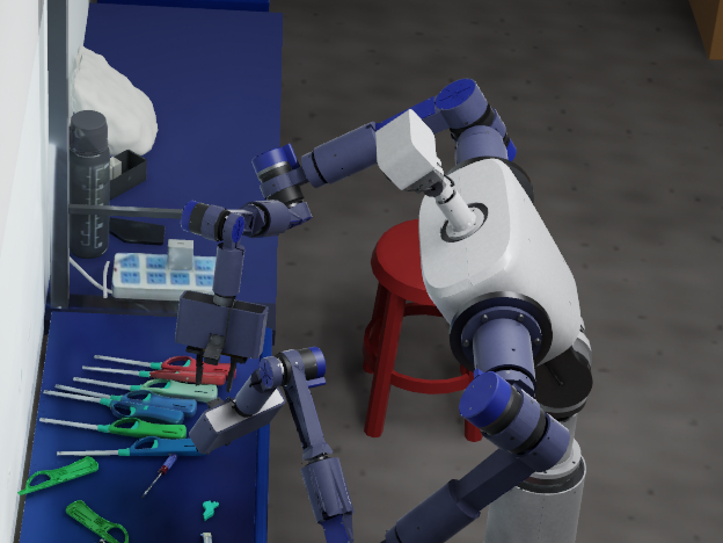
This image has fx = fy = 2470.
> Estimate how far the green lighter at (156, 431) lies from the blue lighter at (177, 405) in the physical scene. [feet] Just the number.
0.3
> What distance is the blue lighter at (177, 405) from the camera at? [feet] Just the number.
14.9
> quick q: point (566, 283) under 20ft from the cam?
Yep
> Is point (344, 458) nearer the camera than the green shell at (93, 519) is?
Nope
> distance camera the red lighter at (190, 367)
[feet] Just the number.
15.2
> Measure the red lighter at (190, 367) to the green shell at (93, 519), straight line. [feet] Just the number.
1.4
